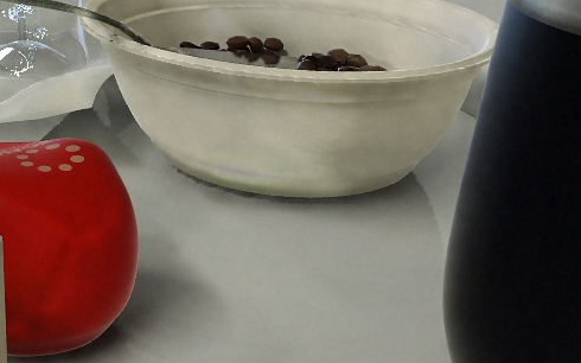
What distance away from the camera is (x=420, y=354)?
0.312 m

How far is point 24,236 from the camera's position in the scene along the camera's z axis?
0.277m

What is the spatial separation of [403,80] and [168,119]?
85 millimetres

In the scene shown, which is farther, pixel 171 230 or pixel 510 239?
pixel 171 230

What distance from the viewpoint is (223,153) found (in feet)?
1.279

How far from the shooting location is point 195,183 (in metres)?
0.416

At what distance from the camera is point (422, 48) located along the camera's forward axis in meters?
0.469

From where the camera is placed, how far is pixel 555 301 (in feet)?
0.709

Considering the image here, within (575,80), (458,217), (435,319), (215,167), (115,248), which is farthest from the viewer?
(215,167)

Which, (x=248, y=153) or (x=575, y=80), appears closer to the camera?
(x=575, y=80)

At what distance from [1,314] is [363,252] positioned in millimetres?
171

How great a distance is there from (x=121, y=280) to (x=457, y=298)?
9.5cm

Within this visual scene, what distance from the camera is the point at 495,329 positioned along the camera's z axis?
0.228 meters

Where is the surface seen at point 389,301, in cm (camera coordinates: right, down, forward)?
(2.9, 3.6, 33.9)

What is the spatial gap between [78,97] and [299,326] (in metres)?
0.143

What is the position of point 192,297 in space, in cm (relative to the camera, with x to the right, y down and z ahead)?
(-2.9, 3.4, 33.3)

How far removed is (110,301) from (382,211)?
5.42 inches

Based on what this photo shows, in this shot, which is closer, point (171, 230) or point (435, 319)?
point (435, 319)

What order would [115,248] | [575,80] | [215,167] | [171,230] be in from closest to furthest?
[575,80]
[115,248]
[171,230]
[215,167]

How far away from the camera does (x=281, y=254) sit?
36.5 cm

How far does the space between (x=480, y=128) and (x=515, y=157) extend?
0.056ft

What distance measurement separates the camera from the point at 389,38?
481 millimetres

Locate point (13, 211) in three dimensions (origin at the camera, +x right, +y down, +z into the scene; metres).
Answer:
(-0.068, 0.007, 0.277)
